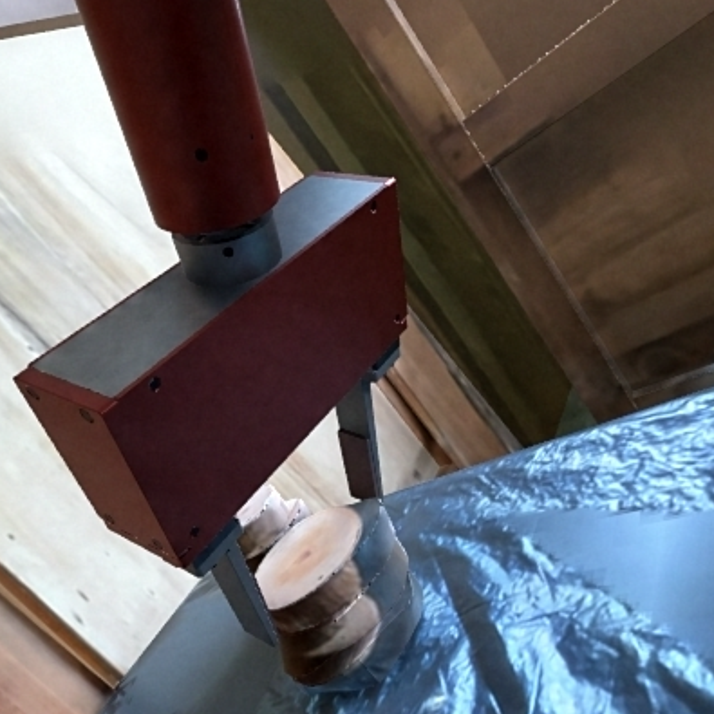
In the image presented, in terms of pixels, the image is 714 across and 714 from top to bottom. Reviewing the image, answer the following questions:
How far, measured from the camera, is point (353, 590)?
0.303 metres

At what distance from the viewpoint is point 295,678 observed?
30.8 cm

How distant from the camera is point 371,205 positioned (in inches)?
10.56

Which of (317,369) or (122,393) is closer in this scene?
(122,393)

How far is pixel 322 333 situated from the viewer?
254 millimetres

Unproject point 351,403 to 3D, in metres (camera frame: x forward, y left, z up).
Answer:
(0.327, 0.003, -0.025)

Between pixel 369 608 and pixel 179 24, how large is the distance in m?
0.252

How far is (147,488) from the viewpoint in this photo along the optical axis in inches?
7.50

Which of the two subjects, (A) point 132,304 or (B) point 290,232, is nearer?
(A) point 132,304

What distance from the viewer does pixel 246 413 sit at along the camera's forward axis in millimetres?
224

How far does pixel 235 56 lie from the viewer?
18.7cm

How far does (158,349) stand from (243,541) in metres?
0.219

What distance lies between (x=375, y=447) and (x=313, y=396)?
0.093 meters

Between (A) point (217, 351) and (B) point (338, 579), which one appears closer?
(A) point (217, 351)

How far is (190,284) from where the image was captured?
0.224 meters

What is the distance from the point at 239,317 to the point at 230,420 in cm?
3.6

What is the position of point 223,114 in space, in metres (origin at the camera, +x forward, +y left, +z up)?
(0.189, 0.038, 0.068)
